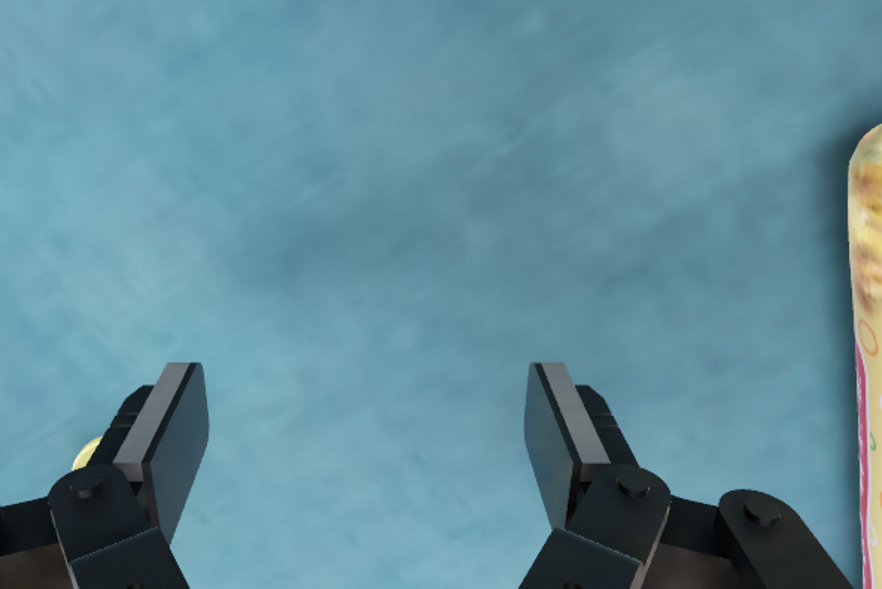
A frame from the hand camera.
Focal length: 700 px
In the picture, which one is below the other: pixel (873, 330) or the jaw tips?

The jaw tips appear below pixel (873, 330) in the picture.

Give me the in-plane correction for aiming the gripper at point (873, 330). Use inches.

Roughly 5.1 inches right and 0.2 inches up.

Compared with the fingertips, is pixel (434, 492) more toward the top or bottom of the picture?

Pixel (434, 492) is closer to the bottom edge than the fingertips.

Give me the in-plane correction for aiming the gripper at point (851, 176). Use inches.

Roughly 4.7 inches right and 1.7 inches up.

